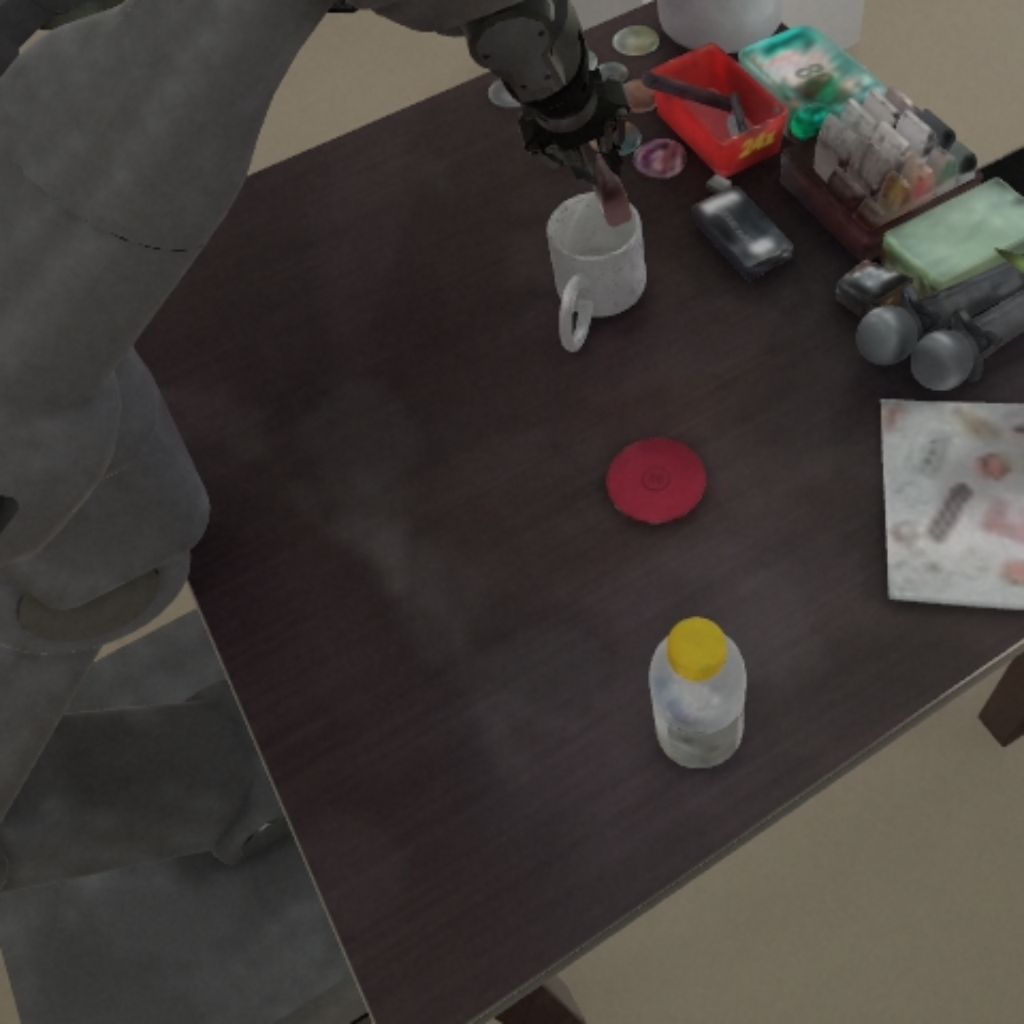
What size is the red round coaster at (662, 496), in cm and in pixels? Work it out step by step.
True size ≈ 9.0 cm
Edges: (605, 480), (706, 480)
Apparent size = 706 − 605 = 101 px
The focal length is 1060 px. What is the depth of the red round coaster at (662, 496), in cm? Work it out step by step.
Distance = focal length × true size / apparent size = 1060 × 9.0 / 101 = 94.5 cm
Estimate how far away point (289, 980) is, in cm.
121.5
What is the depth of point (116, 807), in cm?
111.3
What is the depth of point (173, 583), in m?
0.840
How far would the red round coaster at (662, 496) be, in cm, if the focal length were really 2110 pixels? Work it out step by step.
Distance = focal length × true size / apparent size = 2110 × 9.0 / 101 = 188.0 cm
